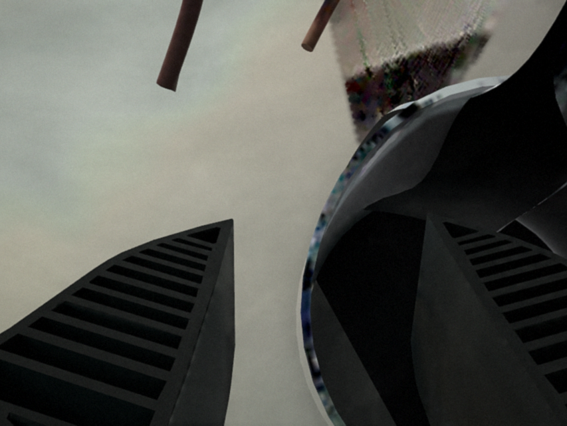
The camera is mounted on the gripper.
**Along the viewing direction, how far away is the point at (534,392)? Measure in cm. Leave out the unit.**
6.0

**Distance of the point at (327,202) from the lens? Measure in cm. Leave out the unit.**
10.2

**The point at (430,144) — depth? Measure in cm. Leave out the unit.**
12.1

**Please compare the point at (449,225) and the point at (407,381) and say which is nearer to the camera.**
point at (449,225)

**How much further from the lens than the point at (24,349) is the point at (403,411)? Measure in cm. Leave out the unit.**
11.6

